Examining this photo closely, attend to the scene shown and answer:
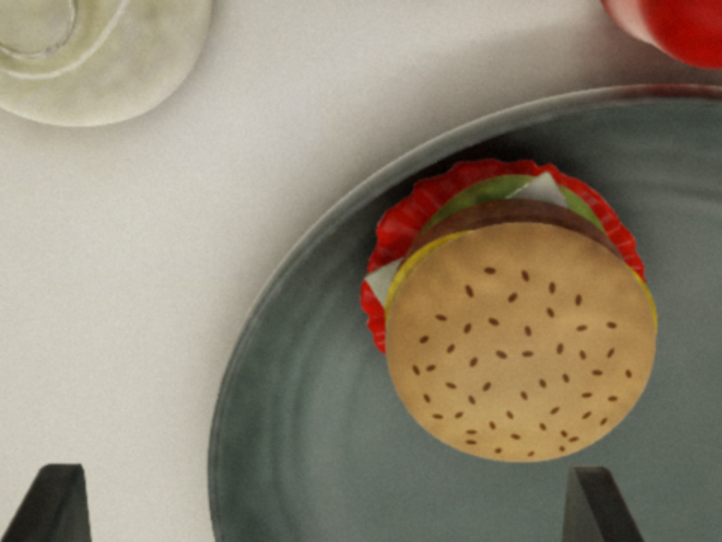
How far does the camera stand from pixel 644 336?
233mm

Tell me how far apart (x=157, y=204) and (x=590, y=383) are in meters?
0.142

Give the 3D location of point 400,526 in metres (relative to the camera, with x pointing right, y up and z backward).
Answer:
(0.014, -0.087, -0.328)

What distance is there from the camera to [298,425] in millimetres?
314

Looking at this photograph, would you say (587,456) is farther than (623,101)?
Yes

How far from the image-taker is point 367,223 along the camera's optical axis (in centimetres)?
28.2

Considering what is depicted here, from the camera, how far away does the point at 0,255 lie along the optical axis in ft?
1.000

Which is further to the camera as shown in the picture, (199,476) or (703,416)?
(199,476)

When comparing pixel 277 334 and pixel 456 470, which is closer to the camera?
pixel 277 334

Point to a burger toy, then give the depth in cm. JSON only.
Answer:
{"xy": [537, 371], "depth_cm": 23.0}

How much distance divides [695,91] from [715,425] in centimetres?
11.9

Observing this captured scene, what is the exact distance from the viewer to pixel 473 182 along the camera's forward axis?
259 millimetres

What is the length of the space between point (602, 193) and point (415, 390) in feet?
0.285

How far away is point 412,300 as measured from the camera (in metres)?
0.234

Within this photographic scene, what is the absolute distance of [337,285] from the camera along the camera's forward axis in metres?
0.294

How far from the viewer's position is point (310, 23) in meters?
0.271

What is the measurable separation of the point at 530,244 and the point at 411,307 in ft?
0.106

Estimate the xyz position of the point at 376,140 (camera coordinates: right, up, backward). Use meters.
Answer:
(0.005, 0.038, -0.283)
